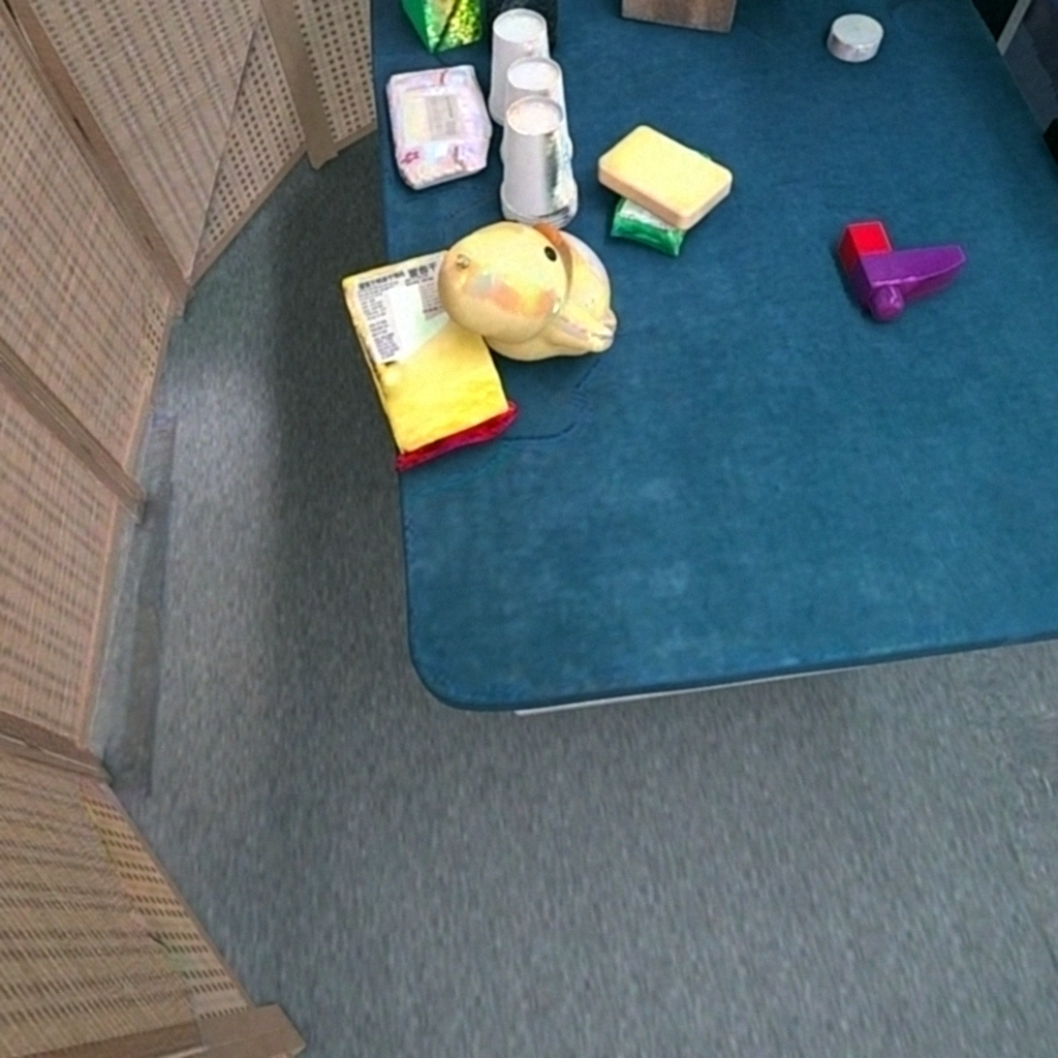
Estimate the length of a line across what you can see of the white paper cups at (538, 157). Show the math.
True size ~ 6.2 cm
Edge pixels: (505, 157), (570, 157)
Size in the image = 570 - 505 = 65 px
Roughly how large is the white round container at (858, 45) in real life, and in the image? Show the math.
True size ~ 5.5 cm
Edge pixels: (830, 29), (878, 45)
Size in the image = sqrt((878 - 830)**2 + (45 - 29)**2) = 51 px
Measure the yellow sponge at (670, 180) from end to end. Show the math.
True size ~ 11.6 cm
Edge pixels: (614, 146), (713, 206)
Size in the image = sqrt((713 - 614)**2 + (206 - 146)**2) = 116 px
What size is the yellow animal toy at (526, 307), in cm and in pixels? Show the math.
True size ~ 11.4 cm
Edge pixels: (517, 221), (533, 359)
Size in the image = sqrt((533 - 517)**2 + (359 - 221)**2) = 139 px
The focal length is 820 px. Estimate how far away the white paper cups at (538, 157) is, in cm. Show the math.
Distance from the camera = focal length * true size / size in the image = 820 * 6.2 / 65 = 78.2 cm
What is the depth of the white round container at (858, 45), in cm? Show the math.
Distance from the camera = focal length * true size / size in the image = 820 * 5.5 / 51 = 88.4 cm
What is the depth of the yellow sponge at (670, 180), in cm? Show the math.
Distance from the camera = focal length * true size / size in the image = 820 * 11.6 / 116 = 82.0 cm
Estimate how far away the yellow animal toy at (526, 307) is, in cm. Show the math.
Distance from the camera = focal length * true size / size in the image = 820 * 11.4 / 139 = 67.3 cm
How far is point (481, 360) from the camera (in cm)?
69.7
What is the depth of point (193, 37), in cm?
150.7
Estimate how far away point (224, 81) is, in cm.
161.1
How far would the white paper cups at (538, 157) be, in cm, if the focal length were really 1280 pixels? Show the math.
Distance from the camera = focal length * true size / size in the image = 1280 * 6.2 / 65 = 122.1 cm
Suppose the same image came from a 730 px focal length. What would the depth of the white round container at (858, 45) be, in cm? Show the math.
Distance from the camera = focal length * true size / size in the image = 730 * 5.5 / 51 = 78.7 cm
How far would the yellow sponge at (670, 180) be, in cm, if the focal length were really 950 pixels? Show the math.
Distance from the camera = focal length * true size / size in the image = 950 * 11.6 / 116 = 95.0 cm
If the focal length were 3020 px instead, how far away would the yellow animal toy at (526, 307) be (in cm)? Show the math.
Distance from the camera = focal length * true size / size in the image = 3020 * 11.4 / 139 = 247.7 cm
